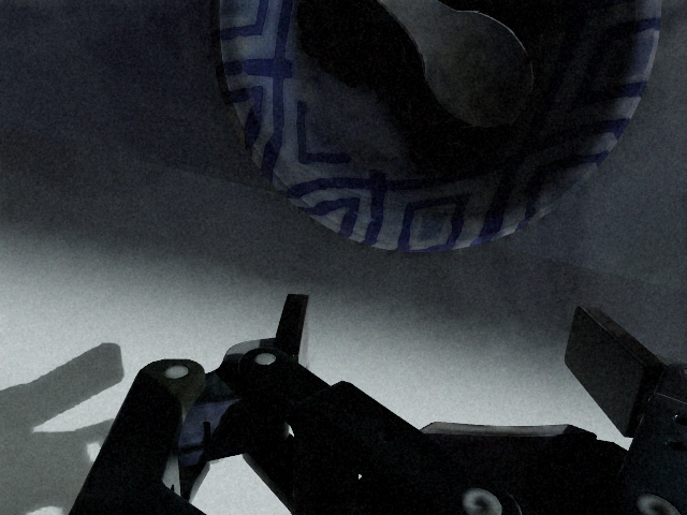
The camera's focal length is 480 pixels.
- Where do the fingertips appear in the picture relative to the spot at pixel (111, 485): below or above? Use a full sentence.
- The fingertips appear above the spot at pixel (111, 485) in the picture.
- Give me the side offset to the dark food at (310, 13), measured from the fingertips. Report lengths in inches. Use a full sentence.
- For the fingers to line up with the dark food at (310, 13), the hand should shift 1.7 in to the left.
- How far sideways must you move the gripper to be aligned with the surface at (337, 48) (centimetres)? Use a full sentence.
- The side offset from the fingertips to the surface at (337, 48) works out to 3.3 cm to the left.
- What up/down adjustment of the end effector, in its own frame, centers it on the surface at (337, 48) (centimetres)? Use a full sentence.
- The up/down offset of the surface at (337, 48) from the tool axis, in the tool frame, is 8.9 cm up.
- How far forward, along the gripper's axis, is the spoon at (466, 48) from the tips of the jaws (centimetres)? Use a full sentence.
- The remaining forward travel before the fingers are even with the spoon at (466, 48) is 4.8 cm.
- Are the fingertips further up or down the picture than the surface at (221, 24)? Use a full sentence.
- In the picture, the fingertips appear further down.
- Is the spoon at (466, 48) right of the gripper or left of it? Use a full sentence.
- Relative to the gripper, the spoon at (466, 48) is on the right.
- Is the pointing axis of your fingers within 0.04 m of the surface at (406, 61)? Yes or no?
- no
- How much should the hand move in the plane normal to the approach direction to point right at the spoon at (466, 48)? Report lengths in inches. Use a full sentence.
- In the tool frame, pointing the fingers straight at the spoon at (466, 48) calls for a shift of 0.6 in to the right and 3.5 in up.
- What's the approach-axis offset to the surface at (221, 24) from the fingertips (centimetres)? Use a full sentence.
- The axial distance from the jaws to the surface at (221, 24) is 2.0 cm.
